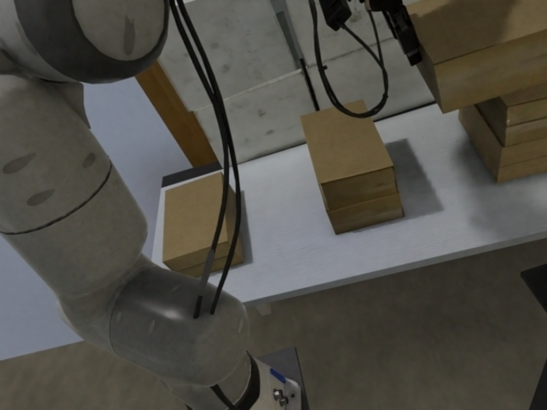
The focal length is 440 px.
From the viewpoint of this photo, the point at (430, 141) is 1028 millimeters away.
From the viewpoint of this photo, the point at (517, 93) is 770 millimeters away.
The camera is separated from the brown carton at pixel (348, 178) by 820 millimeters.
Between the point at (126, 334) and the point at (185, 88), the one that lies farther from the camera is the point at (185, 88).
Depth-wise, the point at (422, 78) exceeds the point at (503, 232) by 232 millimeters.
